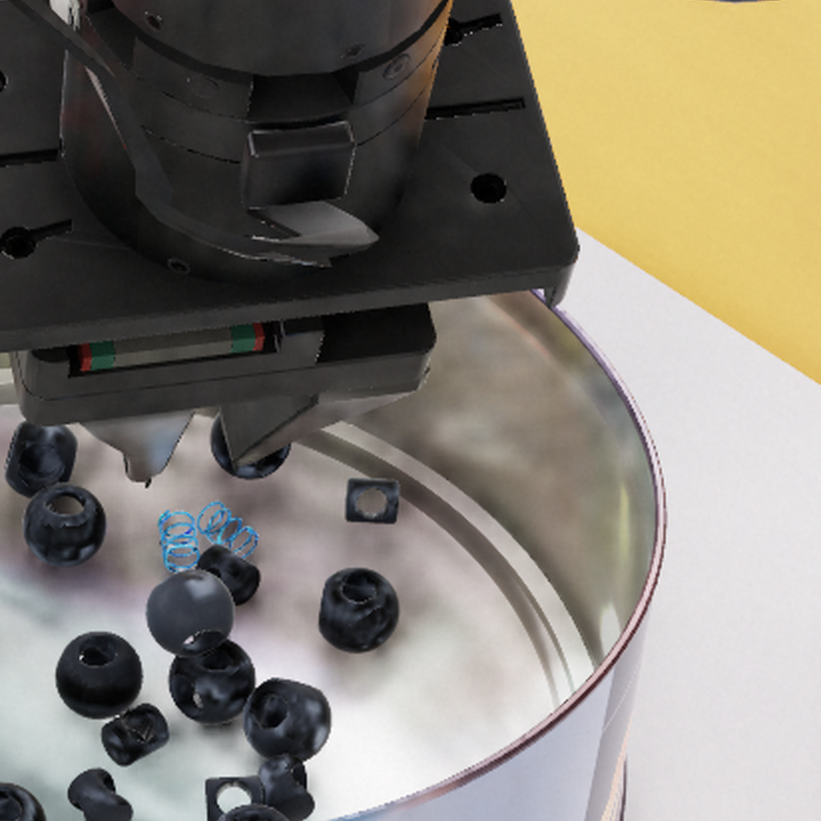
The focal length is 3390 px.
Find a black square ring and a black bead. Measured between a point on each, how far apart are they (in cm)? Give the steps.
Black square ring: at (353, 513), depth ≈ 62.8 cm
Black bead: at (295, 718), depth ≈ 57.7 cm
Difference in the image plane ≈ 3.6 cm
Depth difference = 62.8 − 57.7 = 5.1 cm
Distance = √(difference in the image plane² + depth difference²) = √(3.6² + 5.1²) = 6.2 cm
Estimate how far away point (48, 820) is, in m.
0.577
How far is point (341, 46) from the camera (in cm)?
47.6
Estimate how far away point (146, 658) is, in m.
0.606
